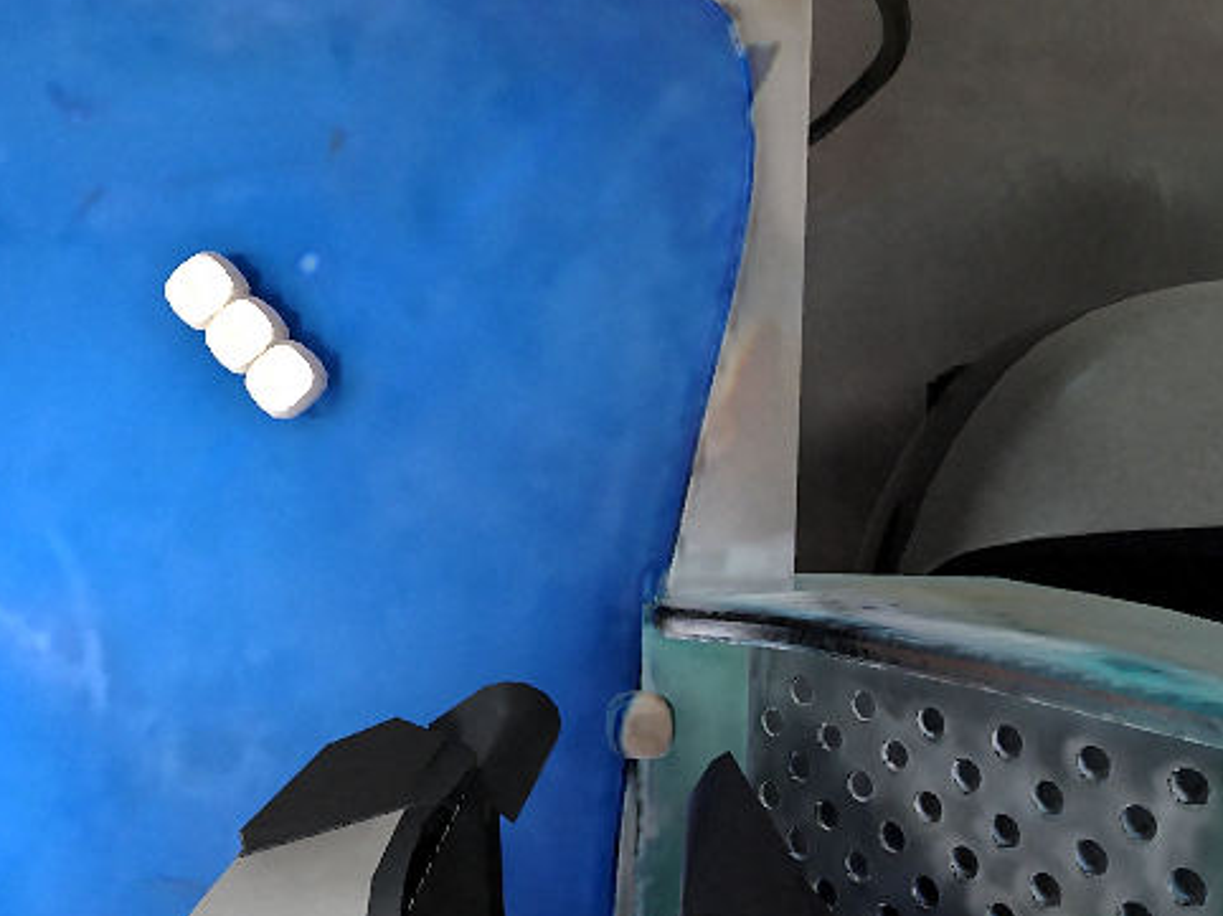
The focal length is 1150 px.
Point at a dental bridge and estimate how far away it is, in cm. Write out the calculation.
Location: (234, 343)
Edges: (183, 265), (310, 405)
Size in pixels = √((310 - 183)² + (405 - 265)²) = 189 px
Real size ≈ 2.5 cm
Depth = focal length × real size / size in pixels = 1150 × 2.5 / 189 = 15.2 cm
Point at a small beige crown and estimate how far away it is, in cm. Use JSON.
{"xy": [630, 724], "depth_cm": 15.8}
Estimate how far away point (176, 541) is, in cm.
16.5
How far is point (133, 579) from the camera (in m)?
0.165
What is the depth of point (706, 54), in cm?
16.4
